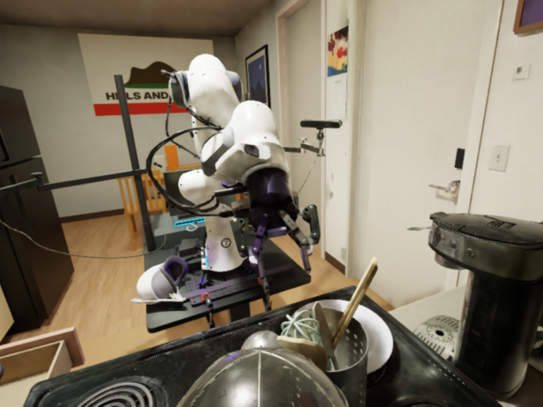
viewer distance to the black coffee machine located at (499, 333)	0.49 m
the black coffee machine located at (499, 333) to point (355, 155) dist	1.81 m
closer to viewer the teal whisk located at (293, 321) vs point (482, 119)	the teal whisk located at (293, 321)
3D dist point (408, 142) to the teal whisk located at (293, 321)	1.68 m
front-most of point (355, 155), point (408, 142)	point (408, 142)
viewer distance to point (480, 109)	1.25 m
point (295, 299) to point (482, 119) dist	1.69 m
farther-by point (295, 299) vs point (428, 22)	0.76 m
